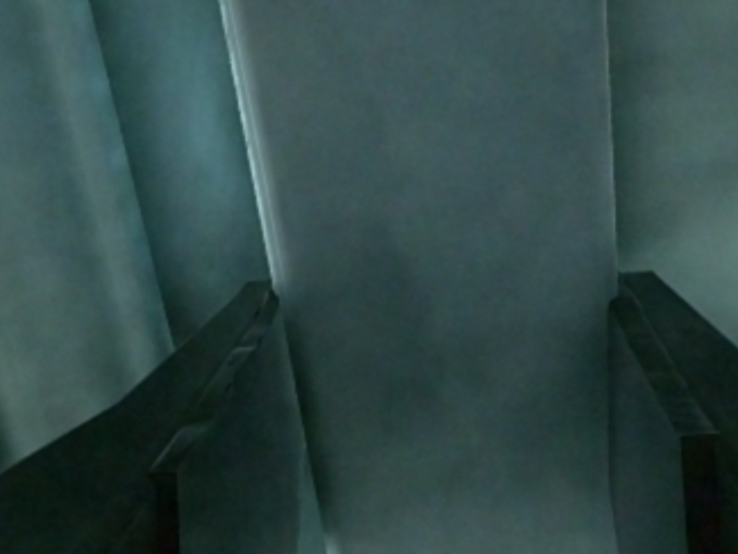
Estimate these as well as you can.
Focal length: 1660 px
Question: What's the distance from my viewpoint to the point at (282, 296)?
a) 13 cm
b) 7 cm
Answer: a

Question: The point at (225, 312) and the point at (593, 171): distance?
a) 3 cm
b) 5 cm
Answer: a

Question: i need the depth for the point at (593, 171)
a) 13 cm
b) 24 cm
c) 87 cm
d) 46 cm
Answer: a

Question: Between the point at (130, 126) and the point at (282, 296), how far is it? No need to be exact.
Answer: 2 cm.

